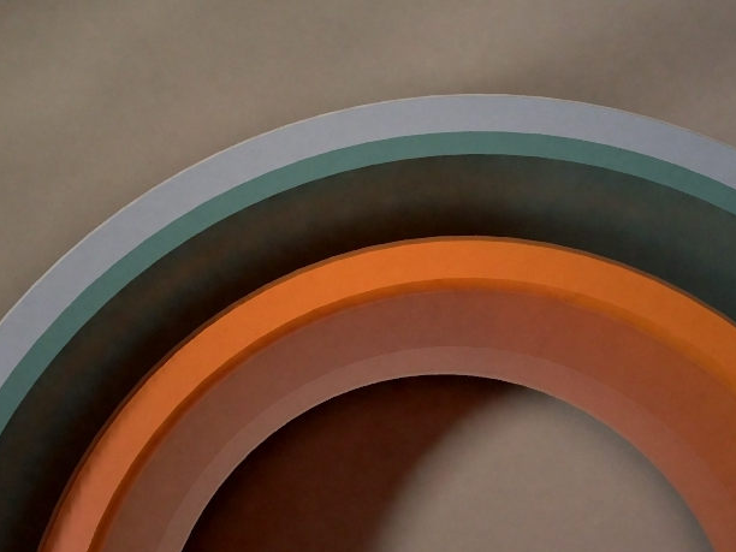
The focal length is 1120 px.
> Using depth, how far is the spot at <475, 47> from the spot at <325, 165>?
62 mm
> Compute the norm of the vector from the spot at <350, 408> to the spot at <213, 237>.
51 mm
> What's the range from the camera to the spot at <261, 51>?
137 mm
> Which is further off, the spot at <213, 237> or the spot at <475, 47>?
The spot at <475, 47>
